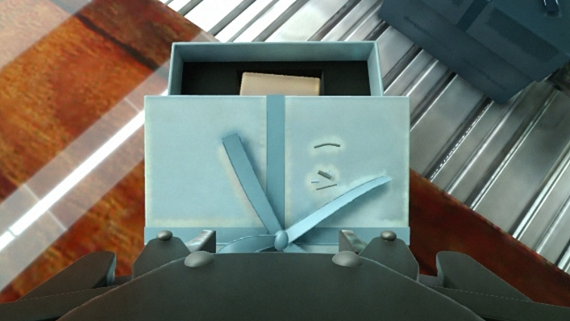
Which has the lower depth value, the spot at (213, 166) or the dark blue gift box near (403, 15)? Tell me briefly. I'd say the spot at (213, 166).
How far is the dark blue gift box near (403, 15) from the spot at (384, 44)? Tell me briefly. The distance is about 1.2 inches.
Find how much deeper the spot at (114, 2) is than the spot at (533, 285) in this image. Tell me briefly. It's 3.1 inches deeper.
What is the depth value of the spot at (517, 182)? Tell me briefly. Somewhere near 11.0 inches.
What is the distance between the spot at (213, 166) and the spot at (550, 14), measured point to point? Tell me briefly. About 10.3 inches, straight-line.
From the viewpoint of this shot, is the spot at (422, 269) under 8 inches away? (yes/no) no
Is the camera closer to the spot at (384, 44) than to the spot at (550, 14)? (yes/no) no
